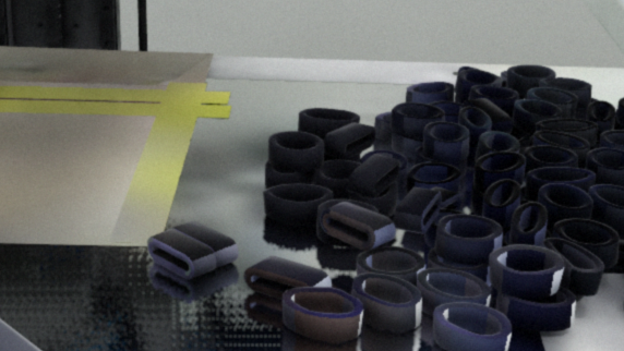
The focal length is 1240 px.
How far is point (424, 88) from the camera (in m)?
0.87
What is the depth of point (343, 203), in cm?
62.9
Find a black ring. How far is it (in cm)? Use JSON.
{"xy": [442, 142], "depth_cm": 72.0}
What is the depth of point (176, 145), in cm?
76.8
